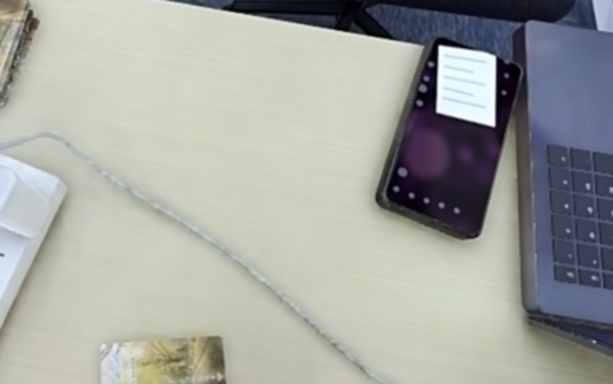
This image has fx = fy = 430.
Between the card at (128, 381) and the spot at pixel (148, 31), what's closest to the camera?
=> the card at (128, 381)
By what amount is the black phone at (455, 82) deeper than the spot at pixel (177, 70) in centimetres?
=> approximately 5.9 centimetres
Let me know the depth of the spot at pixel (234, 269). Use centimetres.
=> approximately 30.8 centimetres
Could you estimate how far the spot at pixel (18, 371) is from the camera in centimetres?
=> approximately 23.9 centimetres
Which is the far one, the spot at pixel (482, 263) or the spot at pixel (158, 234)?
=> the spot at pixel (482, 263)
The black phone at (455, 82) is how far from the card at (128, 381) in centimetres?
=> approximately 33.9 centimetres
What's the distance from my viewpoint to the spot at pixel (272, 313) in centimetres?
=> approximately 30.9 centimetres
Please compute the straight-line distance between the spot at pixel (234, 269) and the spot at pixel (158, 234). Use centimetres.
=> approximately 6.1 centimetres
